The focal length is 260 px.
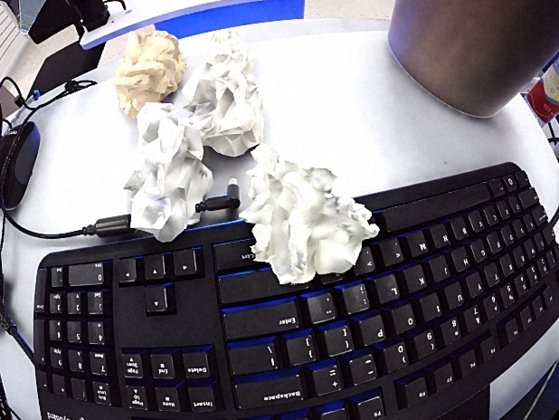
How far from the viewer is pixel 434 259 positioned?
132mm

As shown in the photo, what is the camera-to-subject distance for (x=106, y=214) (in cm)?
16.6

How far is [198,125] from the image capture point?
0.15 m

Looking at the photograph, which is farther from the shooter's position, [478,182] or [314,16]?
[314,16]

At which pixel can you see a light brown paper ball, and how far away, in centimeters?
(156, 75), 15.6 centimeters

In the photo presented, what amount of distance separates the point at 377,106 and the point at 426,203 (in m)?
0.10

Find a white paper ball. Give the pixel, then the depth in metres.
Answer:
(153, 179), 0.125 metres

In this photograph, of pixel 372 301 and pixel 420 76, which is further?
pixel 420 76

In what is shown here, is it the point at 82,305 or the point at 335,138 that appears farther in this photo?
the point at 335,138

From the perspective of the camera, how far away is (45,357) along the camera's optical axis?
0.10 m

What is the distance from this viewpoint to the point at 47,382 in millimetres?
89

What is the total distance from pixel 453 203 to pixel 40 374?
306 millimetres

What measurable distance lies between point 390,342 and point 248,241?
0.318ft

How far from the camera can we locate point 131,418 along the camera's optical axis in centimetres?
9.3

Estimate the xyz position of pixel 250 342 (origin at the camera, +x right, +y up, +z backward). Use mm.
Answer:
(-14, -68, -118)

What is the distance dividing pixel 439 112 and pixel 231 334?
0.25 m

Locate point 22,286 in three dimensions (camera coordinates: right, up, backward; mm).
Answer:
(-233, -76, -141)

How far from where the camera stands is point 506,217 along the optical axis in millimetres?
144

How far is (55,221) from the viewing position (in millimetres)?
162
